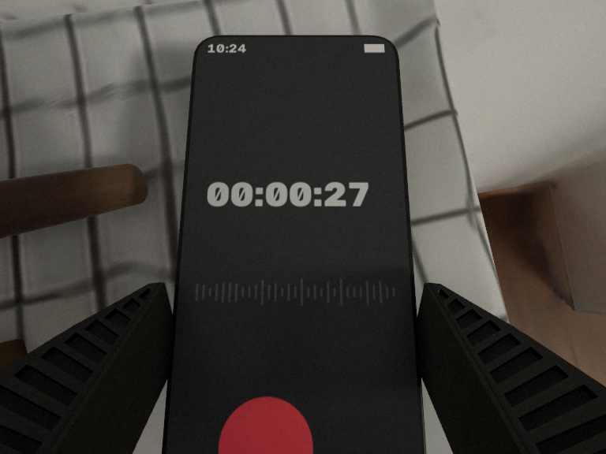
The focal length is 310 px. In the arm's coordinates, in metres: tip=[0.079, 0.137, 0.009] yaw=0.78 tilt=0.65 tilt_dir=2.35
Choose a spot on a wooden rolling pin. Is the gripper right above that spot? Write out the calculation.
Wooden rolling pin: pixel (58, 206)
Spot straight below the gripper: (297, 294)
Error right in the picture ≈ -0.098 m
Error up in the picture ≈ 0.036 m
Picture right, in the arm's axes = (cos(yaw), sin(yaw)) = (cos(0.78), sin(0.78)) = (0.711, 0.703)
Picture up, in the arm's axes = (-sin(yaw), cos(yaw)) = (-0.703, 0.711)
Move = error right * picture right + error up * picture up = -0.098 * (0.711, 0.703) + 0.036 * (-0.703, 0.711) = (-0.095, -0.043) m
Goal = tip + move = (0.079, 0.137) + (-0.095, -0.043) = (-0.016, 0.094) m
Distance to move = sqrt((-0.095)^2 + (-0.043)^2) = 0.104 m
Lined up (within 0.02 m)? 0.104 >= 0.02, so no
